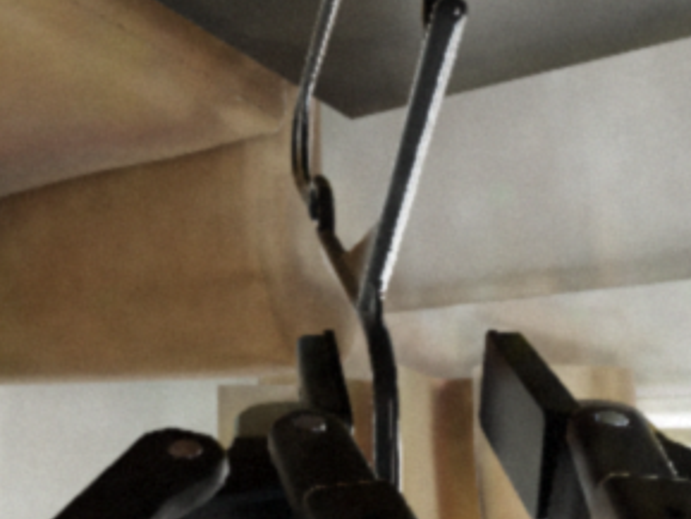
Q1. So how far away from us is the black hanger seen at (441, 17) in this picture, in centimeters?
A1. 16.5 centimeters

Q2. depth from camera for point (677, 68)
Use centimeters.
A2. 119.5 centimeters

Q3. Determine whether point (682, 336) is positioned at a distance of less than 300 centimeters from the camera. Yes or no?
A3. yes

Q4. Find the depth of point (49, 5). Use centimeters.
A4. 74.0 centimeters

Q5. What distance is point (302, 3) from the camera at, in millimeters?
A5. 713 millimeters

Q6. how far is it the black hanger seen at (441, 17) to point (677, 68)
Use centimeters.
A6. 114.1 centimeters

